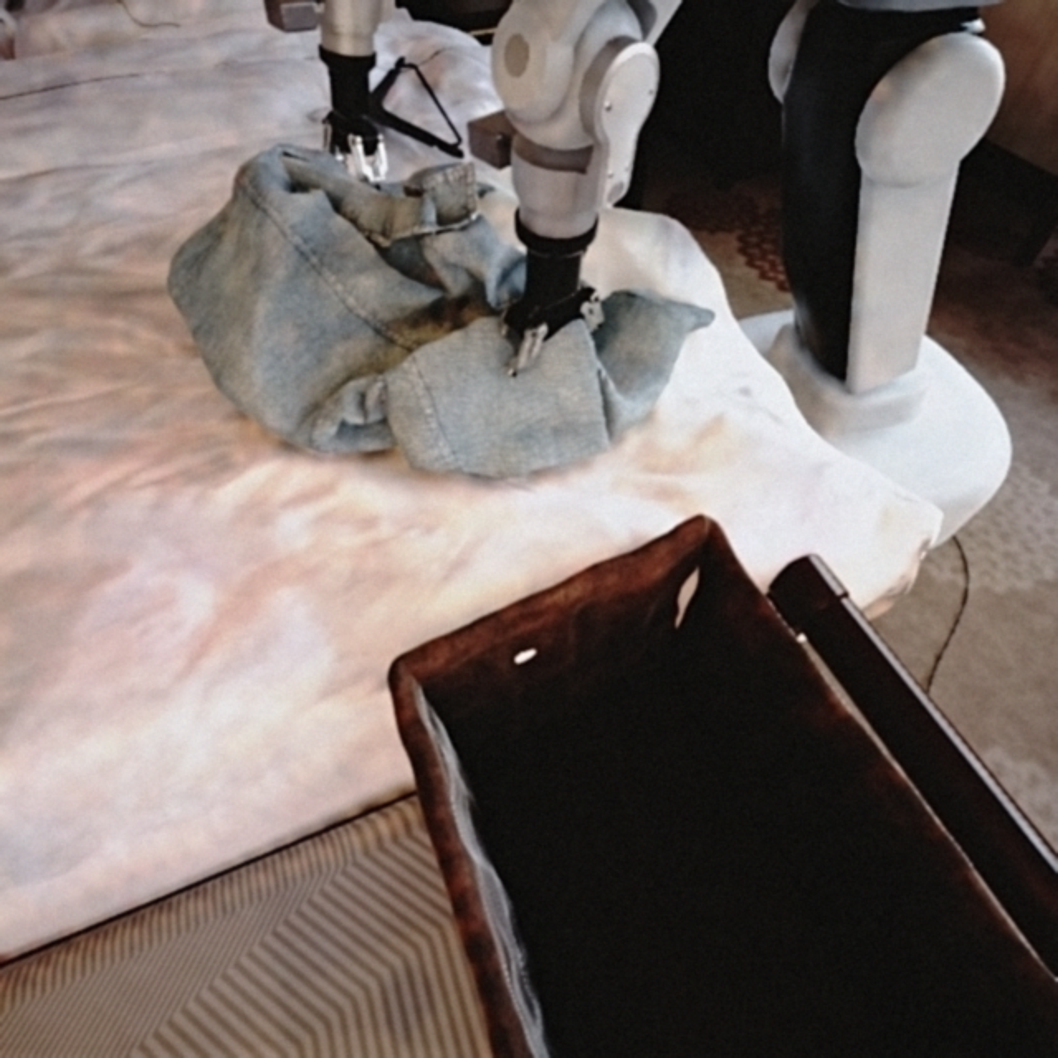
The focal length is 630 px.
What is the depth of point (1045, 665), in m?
1.14
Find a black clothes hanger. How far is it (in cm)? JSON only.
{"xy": [382, 116], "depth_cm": 107.8}
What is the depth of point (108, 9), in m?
1.35
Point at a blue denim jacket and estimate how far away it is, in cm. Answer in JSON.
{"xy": [338, 288], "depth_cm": 62.9}
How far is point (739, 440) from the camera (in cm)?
62.4
